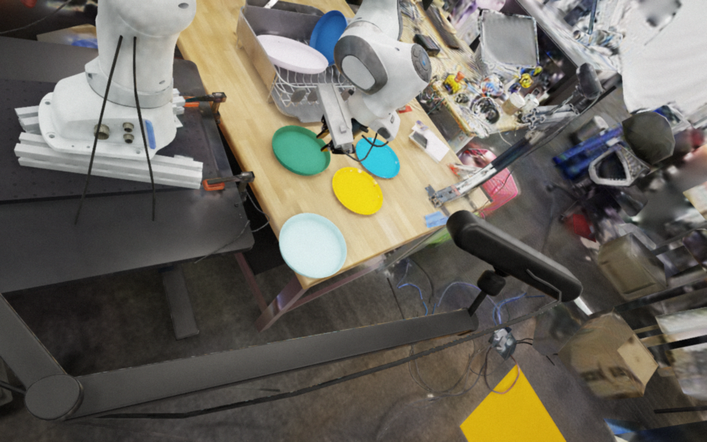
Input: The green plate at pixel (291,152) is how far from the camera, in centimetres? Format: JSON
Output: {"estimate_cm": 103.4}
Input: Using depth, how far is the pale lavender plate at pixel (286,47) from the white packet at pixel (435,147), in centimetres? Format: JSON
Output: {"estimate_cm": 66.9}
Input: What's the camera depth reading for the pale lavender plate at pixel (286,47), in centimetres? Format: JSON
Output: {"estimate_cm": 118.9}
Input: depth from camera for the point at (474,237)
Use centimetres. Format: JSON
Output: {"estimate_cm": 32.8}
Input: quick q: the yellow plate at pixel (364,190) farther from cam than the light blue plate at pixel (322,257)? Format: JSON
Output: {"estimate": true}
